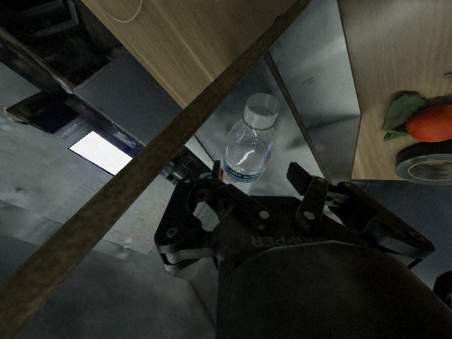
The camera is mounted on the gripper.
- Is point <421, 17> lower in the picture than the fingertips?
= no
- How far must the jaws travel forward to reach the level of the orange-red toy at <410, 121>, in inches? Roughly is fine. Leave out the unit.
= 6
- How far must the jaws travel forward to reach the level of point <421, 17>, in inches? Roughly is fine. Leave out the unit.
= 7
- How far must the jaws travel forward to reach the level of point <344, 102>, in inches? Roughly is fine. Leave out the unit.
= 10
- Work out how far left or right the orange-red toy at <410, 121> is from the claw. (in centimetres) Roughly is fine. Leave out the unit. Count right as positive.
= 38
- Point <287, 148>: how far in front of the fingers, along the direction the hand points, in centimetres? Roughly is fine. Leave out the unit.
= 2
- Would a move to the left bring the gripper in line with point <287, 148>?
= no
